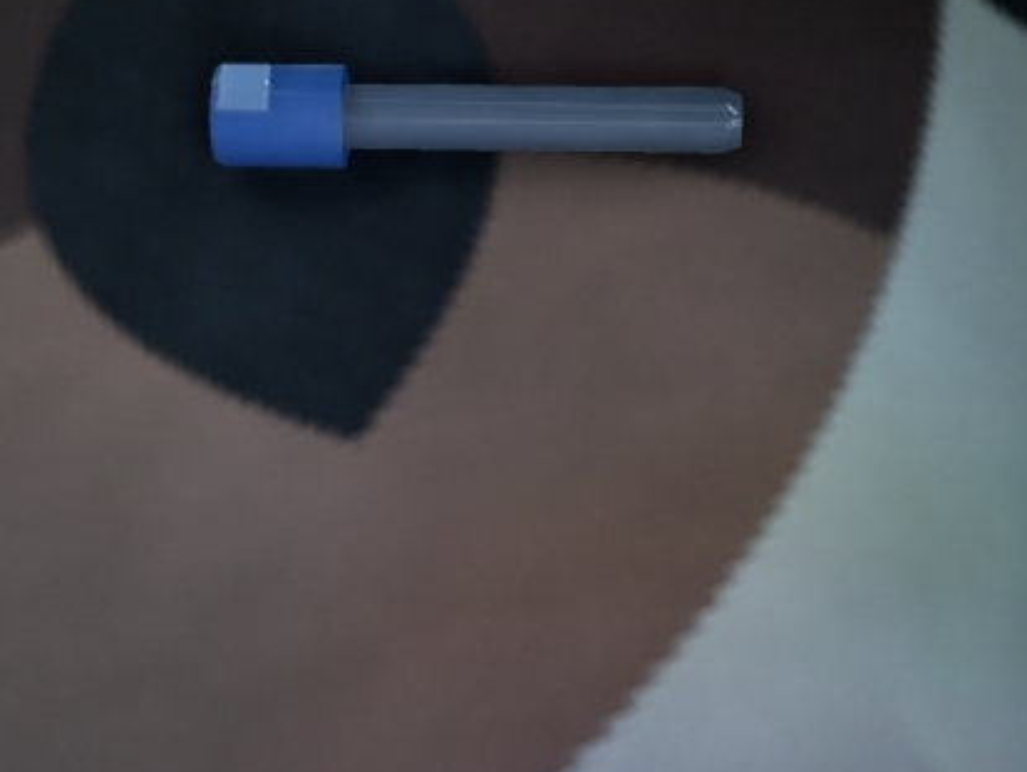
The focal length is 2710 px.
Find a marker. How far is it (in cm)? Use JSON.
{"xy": [326, 107], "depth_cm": 61.9}
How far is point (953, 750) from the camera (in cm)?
56.7
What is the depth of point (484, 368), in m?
0.614
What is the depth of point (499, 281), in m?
0.622
